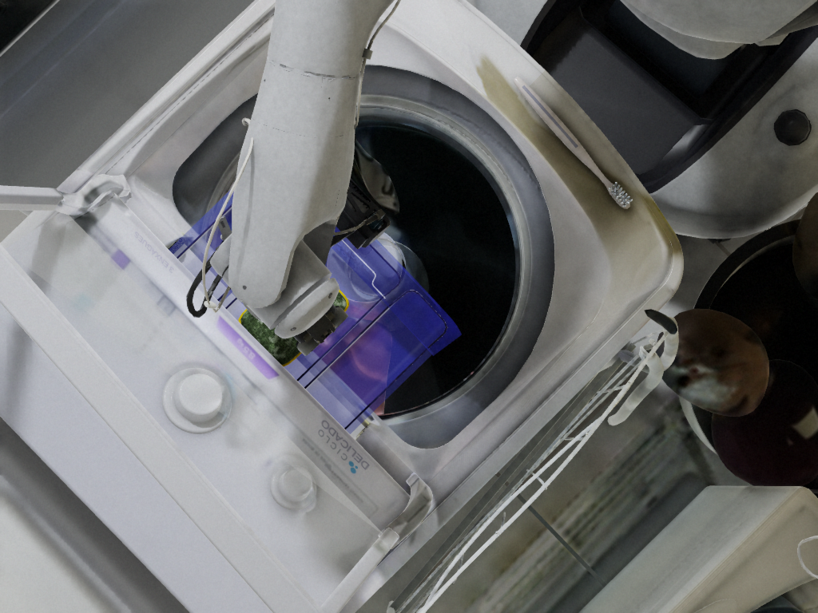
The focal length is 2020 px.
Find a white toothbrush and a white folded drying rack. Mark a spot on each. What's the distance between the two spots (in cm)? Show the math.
White toothbrush: pixel (539, 109), depth ≈ 216.8 cm
White folded drying rack: pixel (651, 363), depth ≈ 209.9 cm
Offset in the image plane ≈ 29.2 cm
Depth offset = 216.8 - 209.9 = 6.9 cm
Straight-line distance = √(offset in the image plane² + depth offset²) = √(29.2² + 6.9²) = 30.0 cm
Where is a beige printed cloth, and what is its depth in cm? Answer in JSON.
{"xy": [375, 172], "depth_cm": 243.4}
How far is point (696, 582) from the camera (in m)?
2.131
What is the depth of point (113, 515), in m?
1.999
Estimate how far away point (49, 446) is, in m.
2.005
